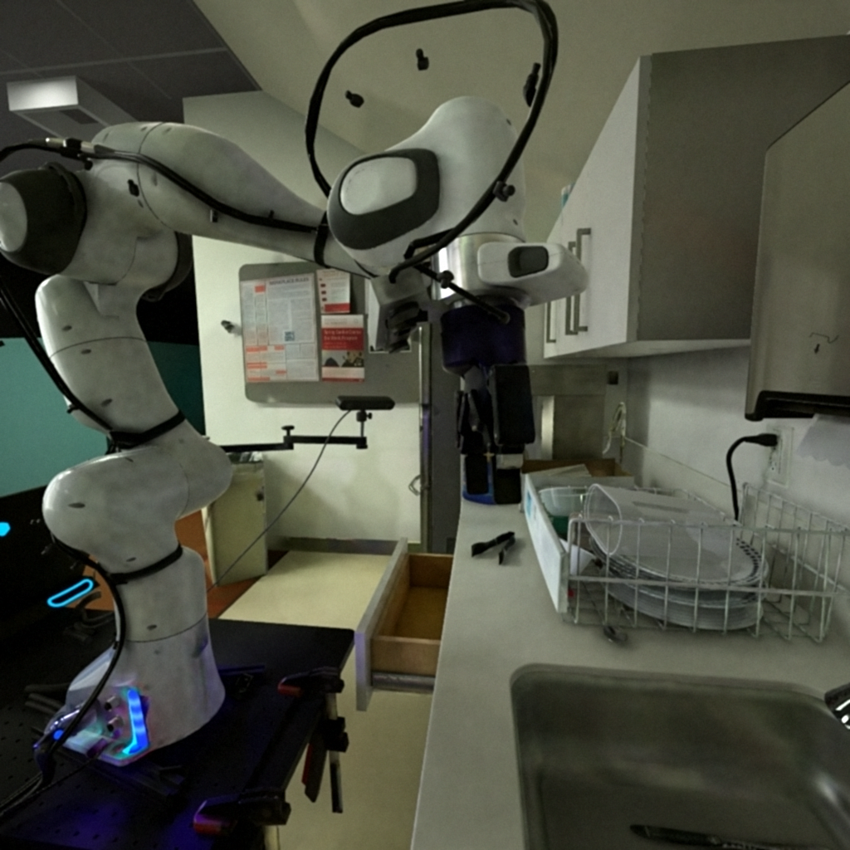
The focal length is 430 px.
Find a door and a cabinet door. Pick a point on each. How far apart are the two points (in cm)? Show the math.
Door: at (554, 328), depth ≈ 151.4 cm
Cabinet door: at (616, 265), depth ≈ 81.7 cm
Difference in the image plane ≈ 9.7 cm
Depth difference = 151.4 − 81.7 = 69.7 cm
Straight-line distance = √(difference in the image plane² + depth difference²) = √(9.7² + 69.7²) = 70.4 cm
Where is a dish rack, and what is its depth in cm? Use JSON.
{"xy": [536, 514], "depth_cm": 93.9}
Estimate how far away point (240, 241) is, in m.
0.50
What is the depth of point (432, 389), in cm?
190.3
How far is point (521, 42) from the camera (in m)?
1.12
